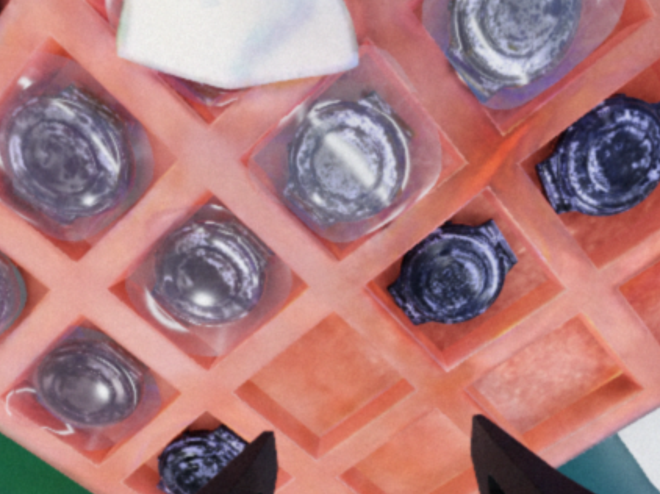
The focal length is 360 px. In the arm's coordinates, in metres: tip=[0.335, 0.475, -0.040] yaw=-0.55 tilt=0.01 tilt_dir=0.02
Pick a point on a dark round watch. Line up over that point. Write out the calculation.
Dark round watch: pixel (443, 275)
Spot straight below the gripper: (369, 336)
Error right in the picture: about 0.032 m
Error up in the picture: about 0.028 m
Picture right, in the arm's axes = (cos(yaw), sin(yaw)) = (cos(-0.55), sin(-0.55)) = (0.853, -0.523)
Picture up, in the arm's axes = (-sin(yaw), cos(yaw)) = (0.523, 0.853)
Move = error right * picture right + error up * picture up = 0.032 * (0.853, -0.523) + 0.028 * (0.523, 0.853) = (0.042, 0.007) m
Goal = tip + move = (0.335, 0.475) + (0.042, 0.007) = (0.377, 0.482) m
Distance to move = sqrt(0.042^2 + 0.007^2) = 0.043 m
Lined up before moving (within 0.02 m)? 0.043 >= 0.02, so no
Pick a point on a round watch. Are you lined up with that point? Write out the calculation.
Round watch: pixel (555, 11)
Spot straight below the gripper: (369, 336)
Error right in the picture: about 0.069 m
Error up in the picture: about 0.125 m
Picture right, in the arm's axes = (cos(yaw), sin(yaw)) = (cos(-0.55), sin(-0.55)) = (0.853, -0.523)
Picture up, in the arm's axes = (-sin(yaw), cos(yaw)) = (0.523, 0.853)
Move = error right * picture right + error up * picture up = 0.069 * (0.853, -0.523) + 0.125 * (0.523, 0.853) = (0.124, 0.071) m
Goal = tip + move = (0.335, 0.475) + (0.124, 0.071) = (0.459, 0.546) m
Distance to move = sqrt(0.124^2 + 0.071^2) = 0.143 m
Lined up (within 0.02 m)? 0.143 >= 0.02, so no
